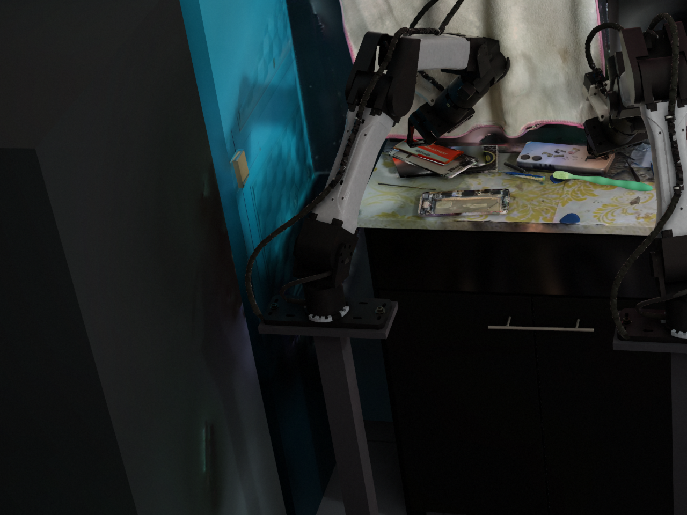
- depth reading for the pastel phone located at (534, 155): 2.70 m
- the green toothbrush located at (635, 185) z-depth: 2.57 m
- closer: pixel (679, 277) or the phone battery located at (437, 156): pixel (679, 277)
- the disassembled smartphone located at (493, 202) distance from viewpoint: 2.60 m
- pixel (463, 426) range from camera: 2.83 m
